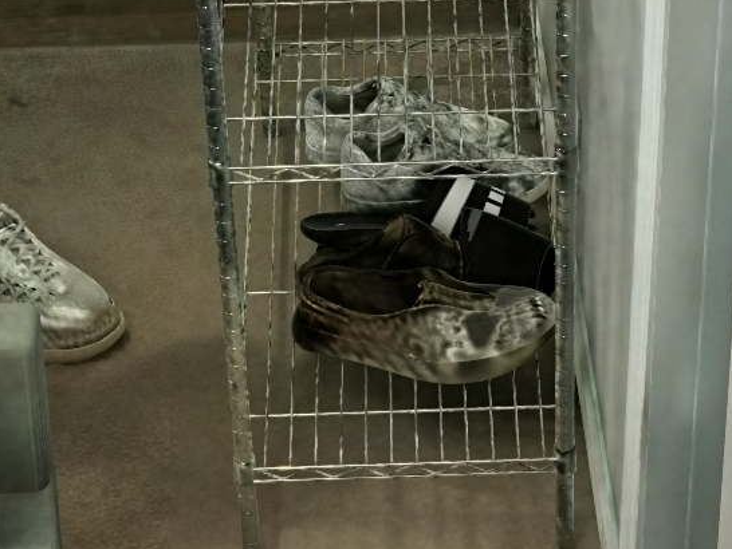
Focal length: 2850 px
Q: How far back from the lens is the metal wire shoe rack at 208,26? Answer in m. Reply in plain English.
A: The metal wire shoe rack at 208,26 sits about 2.97 meters away.
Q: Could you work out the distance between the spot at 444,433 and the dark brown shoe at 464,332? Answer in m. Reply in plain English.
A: Looks like 0.24 meters.
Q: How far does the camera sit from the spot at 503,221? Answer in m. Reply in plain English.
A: It's about 3.55 meters away.
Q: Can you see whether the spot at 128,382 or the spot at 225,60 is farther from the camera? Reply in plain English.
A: Farther: the spot at 225,60
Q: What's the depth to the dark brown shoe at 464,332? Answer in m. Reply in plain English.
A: It's roughly 3.41 meters from the lens.
